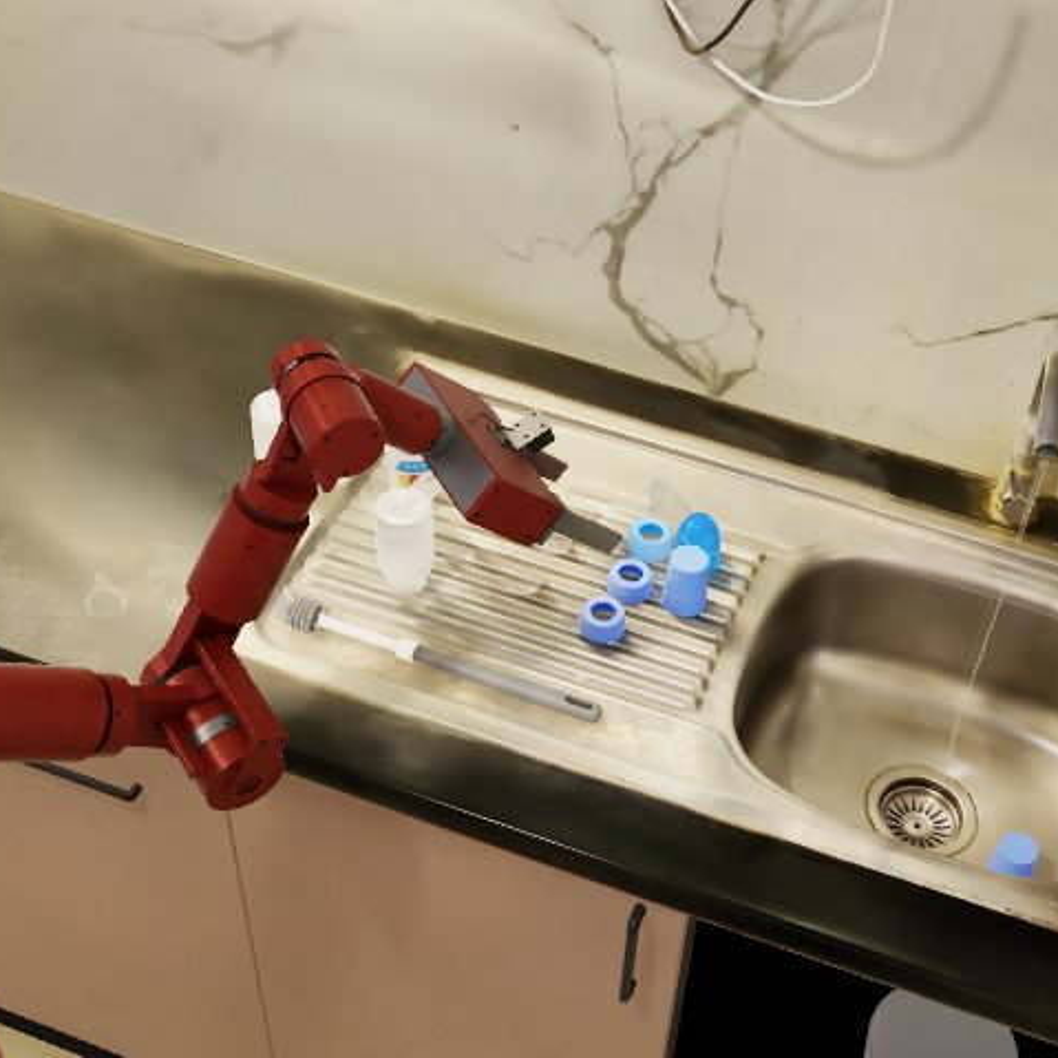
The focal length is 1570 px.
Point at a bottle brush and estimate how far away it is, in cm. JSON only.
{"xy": [500, 681], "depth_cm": 140.7}
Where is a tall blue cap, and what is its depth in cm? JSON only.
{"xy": [688, 582], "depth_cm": 147.3}
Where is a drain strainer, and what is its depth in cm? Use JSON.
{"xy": [922, 809], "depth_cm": 163.0}
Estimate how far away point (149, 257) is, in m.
1.839
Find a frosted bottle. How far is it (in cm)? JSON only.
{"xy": [396, 548], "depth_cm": 144.1}
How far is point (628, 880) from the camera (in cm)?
129.1
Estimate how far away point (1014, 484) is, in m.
1.552
